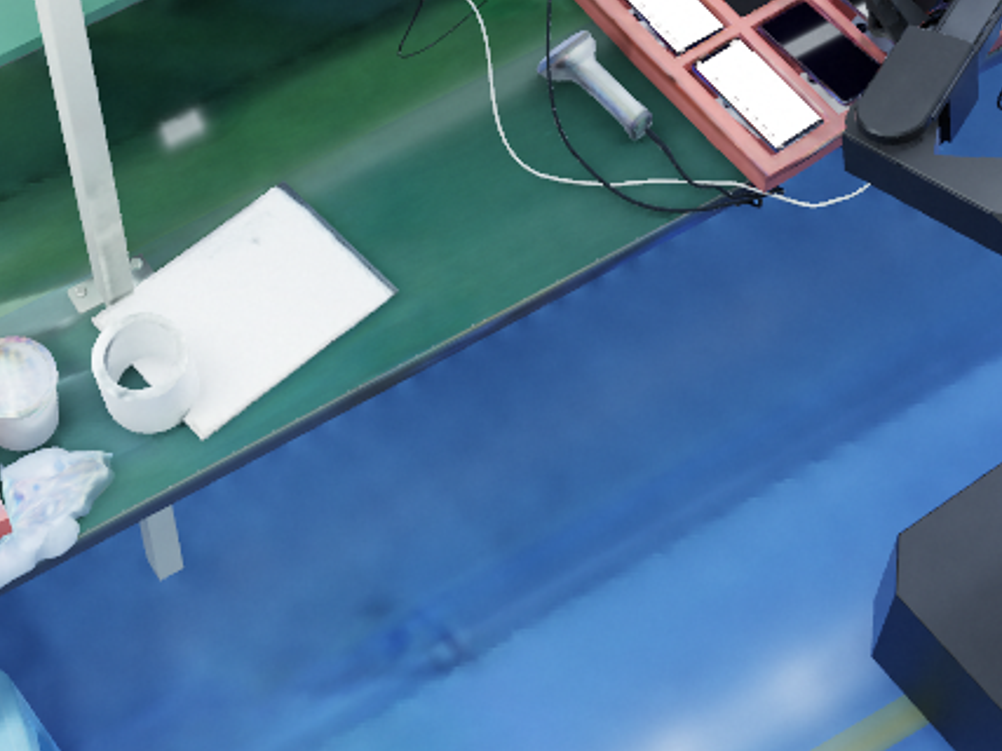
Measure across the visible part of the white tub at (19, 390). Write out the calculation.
Real size ≈ 13.1 cm
Edge pixels: (11, 337), (11, 450)
Apparent size = 450 - 337 = 113 px
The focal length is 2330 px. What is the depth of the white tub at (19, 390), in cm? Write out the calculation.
Distance = focal length · real size / apparent size = 2330 · 13.1 / 113 = 270.1 cm
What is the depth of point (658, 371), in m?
3.57
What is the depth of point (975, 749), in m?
3.10
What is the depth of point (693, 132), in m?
2.91
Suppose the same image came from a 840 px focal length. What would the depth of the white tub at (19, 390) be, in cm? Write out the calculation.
Distance = focal length · real size / apparent size = 840 · 13.1 / 113 = 97.4 cm
